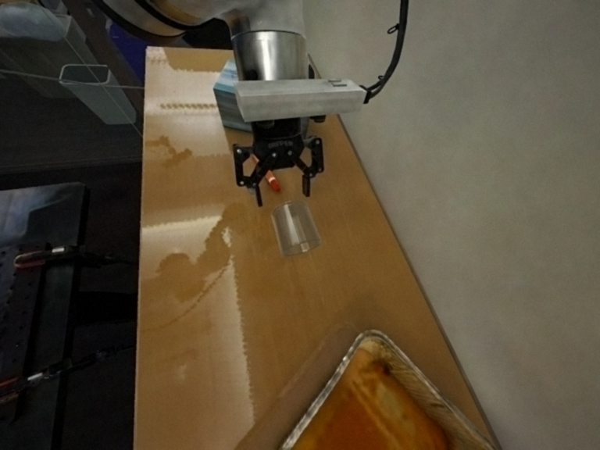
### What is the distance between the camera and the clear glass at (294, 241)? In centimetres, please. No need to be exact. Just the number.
30

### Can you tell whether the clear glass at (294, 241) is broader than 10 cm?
No

